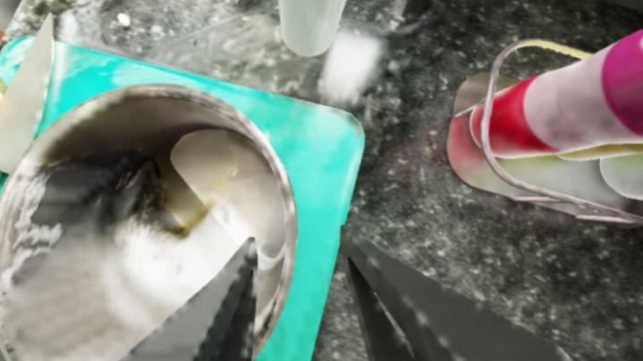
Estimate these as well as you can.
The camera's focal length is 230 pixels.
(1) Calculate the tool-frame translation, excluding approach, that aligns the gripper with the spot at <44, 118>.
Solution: left 244 millimetres / up 27 millimetres
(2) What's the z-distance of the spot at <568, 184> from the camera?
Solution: roughly 243 millimetres
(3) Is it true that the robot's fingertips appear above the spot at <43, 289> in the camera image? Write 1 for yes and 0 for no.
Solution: 1
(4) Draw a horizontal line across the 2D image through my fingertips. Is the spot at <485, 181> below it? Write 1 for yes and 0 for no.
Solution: 0
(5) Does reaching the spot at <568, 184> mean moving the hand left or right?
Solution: right
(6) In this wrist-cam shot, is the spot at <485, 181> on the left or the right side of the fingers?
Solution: right
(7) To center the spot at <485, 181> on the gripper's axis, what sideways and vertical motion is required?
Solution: right 207 millimetres / down 36 millimetres
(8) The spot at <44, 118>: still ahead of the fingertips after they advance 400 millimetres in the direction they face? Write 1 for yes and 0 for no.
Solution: 0
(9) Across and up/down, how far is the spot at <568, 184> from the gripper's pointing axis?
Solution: right 298 millimetres / down 41 millimetres
